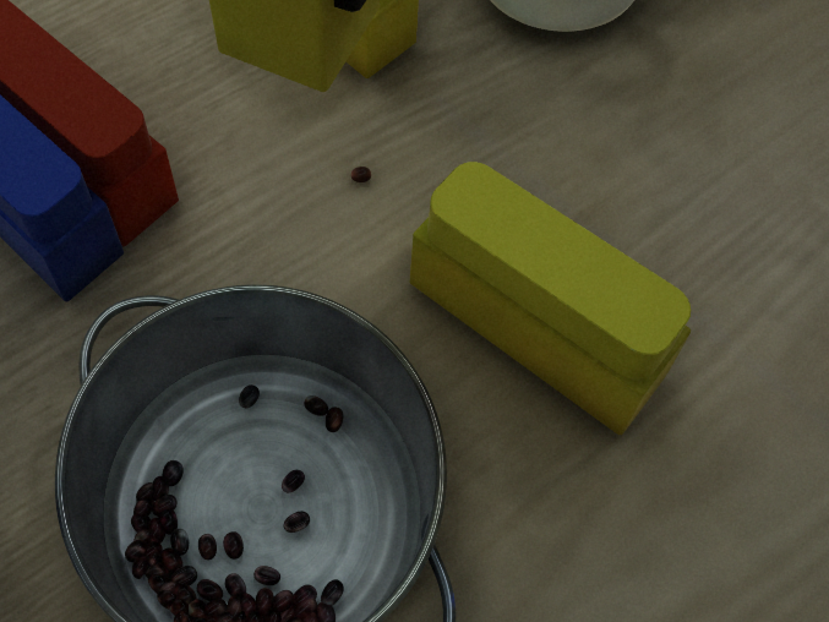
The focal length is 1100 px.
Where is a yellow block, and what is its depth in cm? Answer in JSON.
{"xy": [604, 332], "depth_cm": 35.3}
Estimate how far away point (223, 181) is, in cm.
46.6
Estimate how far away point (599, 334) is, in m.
0.356
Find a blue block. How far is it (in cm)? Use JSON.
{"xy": [39, 216], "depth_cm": 39.5}
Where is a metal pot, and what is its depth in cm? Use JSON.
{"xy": [391, 445], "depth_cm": 39.2}
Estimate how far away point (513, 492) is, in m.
0.384
